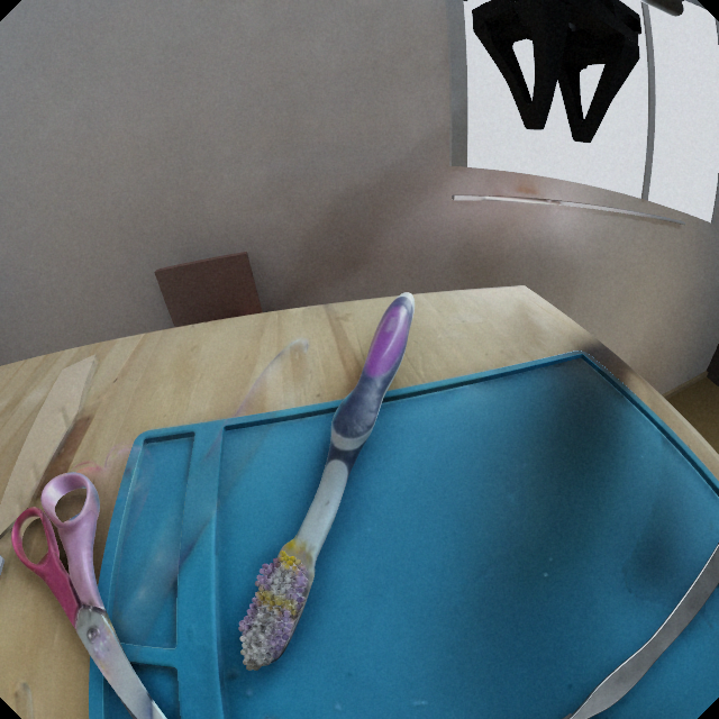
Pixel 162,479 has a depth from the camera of 11.2 cm.
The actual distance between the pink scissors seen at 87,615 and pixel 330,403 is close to 12.6 cm.
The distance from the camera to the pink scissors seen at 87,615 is 5.8 cm.
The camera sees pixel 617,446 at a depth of 11.5 cm.
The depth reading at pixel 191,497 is 10.4 cm.
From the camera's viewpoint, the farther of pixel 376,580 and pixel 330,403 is pixel 330,403.
